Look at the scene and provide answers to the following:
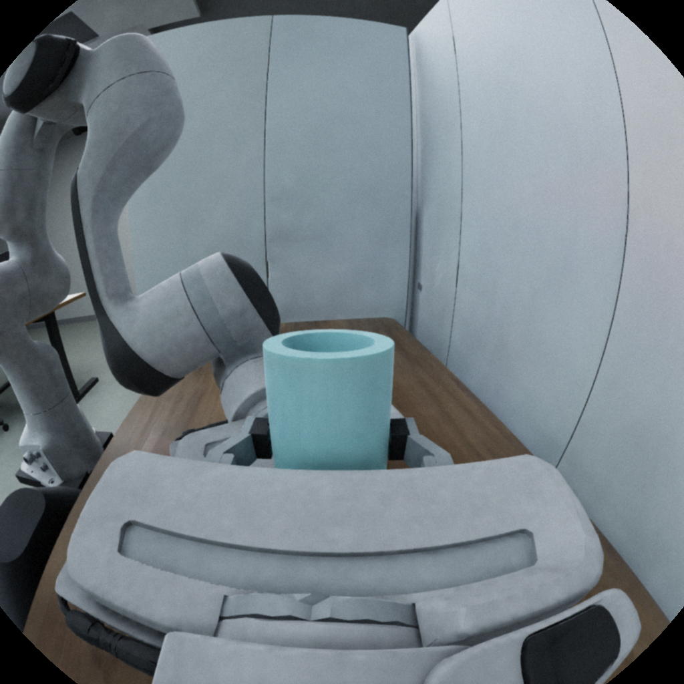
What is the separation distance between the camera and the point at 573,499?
0.253 ft

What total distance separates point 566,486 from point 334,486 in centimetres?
9.3

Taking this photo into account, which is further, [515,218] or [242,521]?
[515,218]

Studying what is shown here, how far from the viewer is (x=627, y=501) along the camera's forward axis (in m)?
0.215

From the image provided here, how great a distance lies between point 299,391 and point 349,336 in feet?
0.182

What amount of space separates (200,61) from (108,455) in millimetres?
950

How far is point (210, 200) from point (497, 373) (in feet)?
2.587

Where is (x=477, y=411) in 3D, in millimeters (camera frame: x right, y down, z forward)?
(212, 108, 426)

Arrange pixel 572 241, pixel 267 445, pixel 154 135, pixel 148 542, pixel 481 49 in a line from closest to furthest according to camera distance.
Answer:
1. pixel 148 542
2. pixel 267 445
3. pixel 154 135
4. pixel 572 241
5. pixel 481 49

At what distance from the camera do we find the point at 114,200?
0.208m

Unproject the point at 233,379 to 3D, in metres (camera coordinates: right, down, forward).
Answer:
(-0.101, 0.035, 0.262)

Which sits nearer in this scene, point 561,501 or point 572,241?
point 561,501

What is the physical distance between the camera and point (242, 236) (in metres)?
0.719

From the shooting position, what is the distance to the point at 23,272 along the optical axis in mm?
253

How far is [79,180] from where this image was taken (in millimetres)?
173

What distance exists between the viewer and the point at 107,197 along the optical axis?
0.642 ft

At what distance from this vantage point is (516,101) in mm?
336
